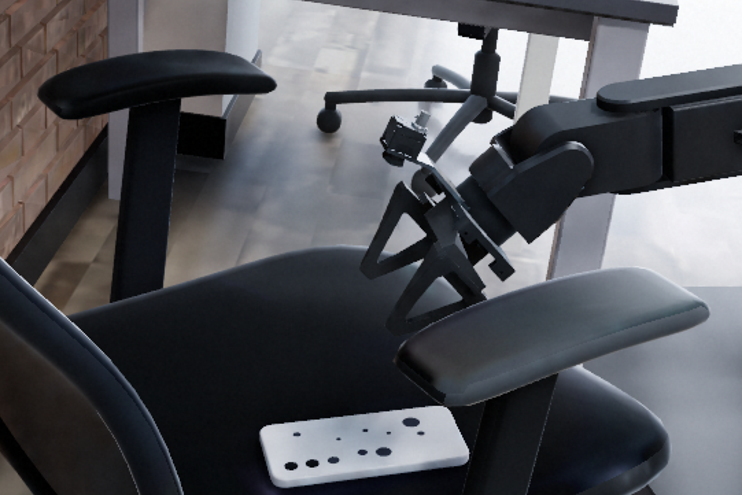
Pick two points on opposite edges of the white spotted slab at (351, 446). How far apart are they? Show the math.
Real size ≈ 16.3 cm
Opposite edges: (264, 458), (460, 433)
Size in pixels = √((460 − 264)² + (458 − 433)²) = 198 px
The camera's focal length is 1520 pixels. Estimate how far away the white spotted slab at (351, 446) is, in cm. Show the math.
Distance = focal length × real size / size in pixels = 1520 × 16.3 / 198 = 125.1 cm
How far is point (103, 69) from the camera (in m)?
1.410
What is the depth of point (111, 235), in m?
2.598
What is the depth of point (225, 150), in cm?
298.7
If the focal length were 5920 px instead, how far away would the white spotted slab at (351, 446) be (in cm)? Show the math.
Distance = focal length × real size / size in pixels = 5920 × 16.3 / 198 = 487.4 cm
